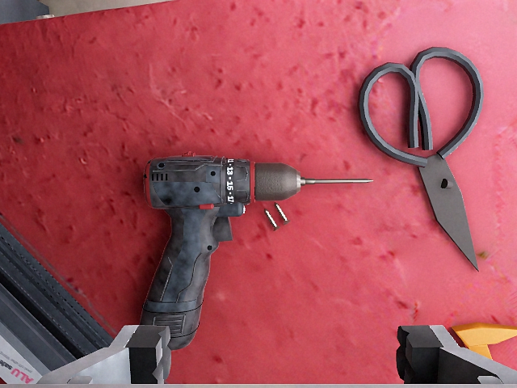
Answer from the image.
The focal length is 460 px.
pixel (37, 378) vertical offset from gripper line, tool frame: down by 16.2 centimetres
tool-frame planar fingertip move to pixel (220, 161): left by 5.4 centimetres, up by 3.2 centimetres
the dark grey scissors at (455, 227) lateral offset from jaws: right by 17.4 centimetres
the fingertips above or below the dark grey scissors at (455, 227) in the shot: below
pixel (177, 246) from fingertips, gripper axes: left by 9.5 centimetres, down by 4.5 centimetres, forward by 25.4 centimetres
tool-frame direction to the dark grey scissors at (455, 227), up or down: down
